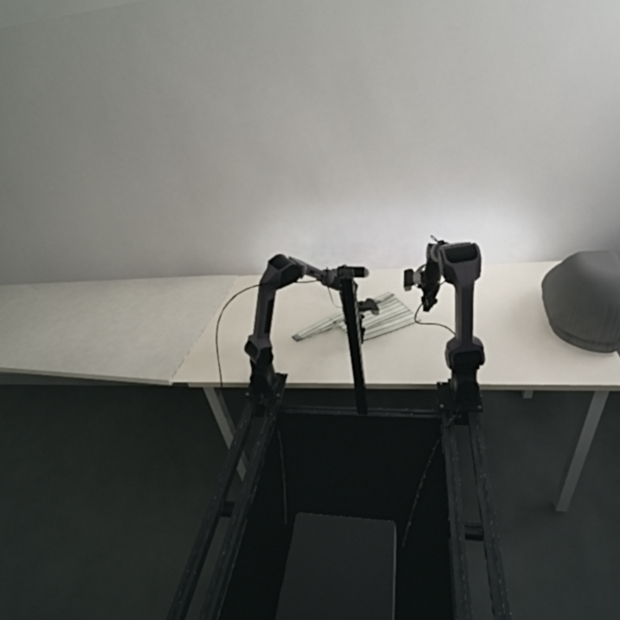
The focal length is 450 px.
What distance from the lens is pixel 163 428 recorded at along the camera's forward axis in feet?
8.00

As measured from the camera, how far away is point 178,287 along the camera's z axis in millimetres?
2120

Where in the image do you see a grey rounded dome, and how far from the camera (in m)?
(601, 297), 1.297 m

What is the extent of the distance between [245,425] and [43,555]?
4.391ft

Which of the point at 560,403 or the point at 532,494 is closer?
the point at 532,494

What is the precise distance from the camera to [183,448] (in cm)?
230.1

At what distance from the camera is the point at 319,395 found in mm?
2459

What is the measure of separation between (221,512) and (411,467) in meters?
0.52

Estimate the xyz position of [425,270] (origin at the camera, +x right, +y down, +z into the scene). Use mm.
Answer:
(368, -125, 1423)

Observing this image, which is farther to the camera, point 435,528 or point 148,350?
point 148,350

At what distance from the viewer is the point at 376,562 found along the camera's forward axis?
3.098 ft

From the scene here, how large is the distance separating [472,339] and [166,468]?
1.70m

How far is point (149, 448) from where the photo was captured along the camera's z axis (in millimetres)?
2340

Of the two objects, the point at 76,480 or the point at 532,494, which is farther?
the point at 76,480

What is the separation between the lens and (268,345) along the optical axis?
135.7cm

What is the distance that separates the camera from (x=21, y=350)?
1897 mm

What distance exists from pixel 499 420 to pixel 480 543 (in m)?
0.63

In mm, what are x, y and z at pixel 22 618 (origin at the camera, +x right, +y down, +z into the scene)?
(-1130, 1212, 1746)
